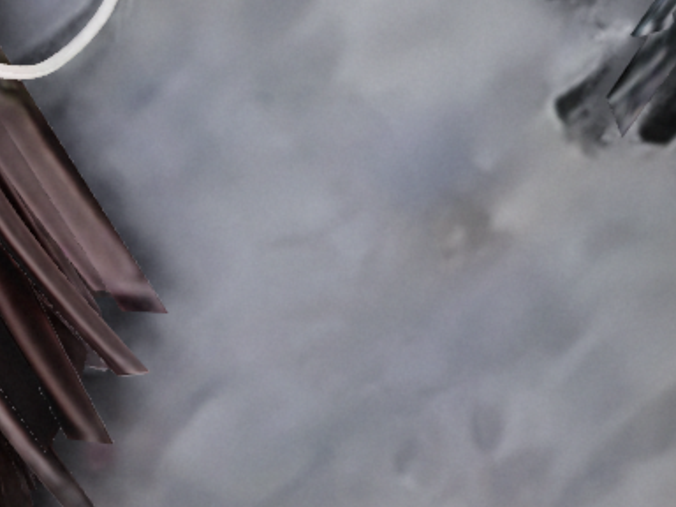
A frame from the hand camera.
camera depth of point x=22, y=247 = 19.3 centimeters
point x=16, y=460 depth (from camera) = 21.6 centimeters
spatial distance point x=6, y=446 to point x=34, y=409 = 1.4 centimeters
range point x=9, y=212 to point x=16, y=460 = 5.1 centimeters
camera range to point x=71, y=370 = 20.0 centimeters
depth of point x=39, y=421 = 20.3 centimeters
